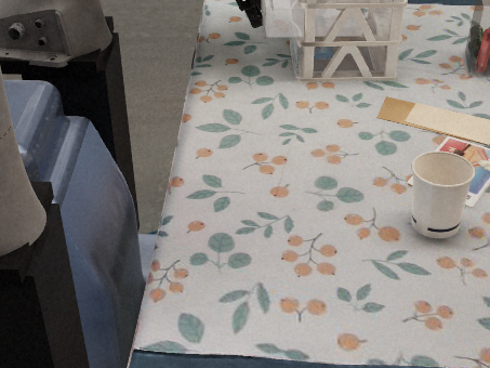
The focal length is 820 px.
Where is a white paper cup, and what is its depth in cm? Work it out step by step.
Location: (440, 179)
Edge pixels: (442, 151), (442, 237)
Size in the image = 237 − 151 = 86 px
Real size ≈ 10.5 cm
Depth = focal length × real size ÷ size in the image = 820 × 10.5 ÷ 86 = 100.1 cm
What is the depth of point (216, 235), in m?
1.002
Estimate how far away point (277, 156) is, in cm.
113.8
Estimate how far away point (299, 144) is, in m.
1.161
